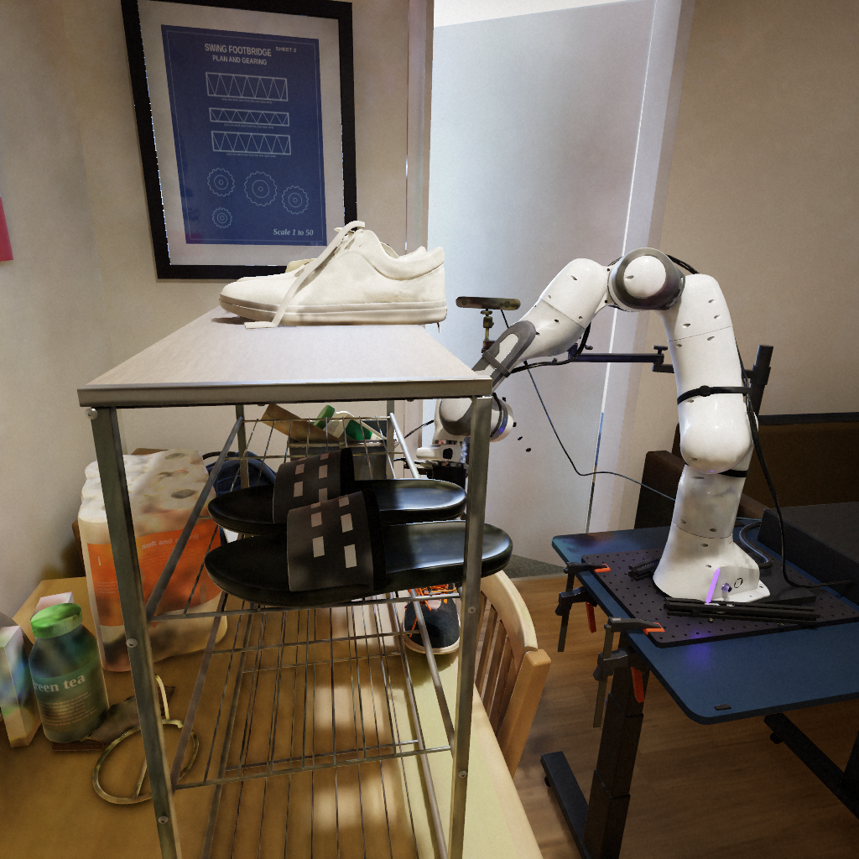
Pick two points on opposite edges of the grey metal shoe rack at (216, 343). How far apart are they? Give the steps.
Real size ~ 29.7 cm
Opposite edges: (117, 582), (480, 582)
Apparent size = 480 - 117 = 363 px
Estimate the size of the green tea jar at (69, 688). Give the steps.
Real size ~ 20.5 cm
Opposite edges: (53, 605), (80, 738)
Apparent size = sqrt((80 - 53)**2 + (738 - 605)**2) = 136 px
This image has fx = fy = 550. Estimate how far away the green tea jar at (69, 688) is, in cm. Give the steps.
Depth = focal length * real size / apparent size = 550 * 20.5 / 136 = 82.9 cm
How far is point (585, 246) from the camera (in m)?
2.287
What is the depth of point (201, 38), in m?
1.588
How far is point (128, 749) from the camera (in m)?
0.822
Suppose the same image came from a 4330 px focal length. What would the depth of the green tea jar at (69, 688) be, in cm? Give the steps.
Depth = focal length * real size / apparent size = 4330 * 20.5 / 136 = 652.7 cm
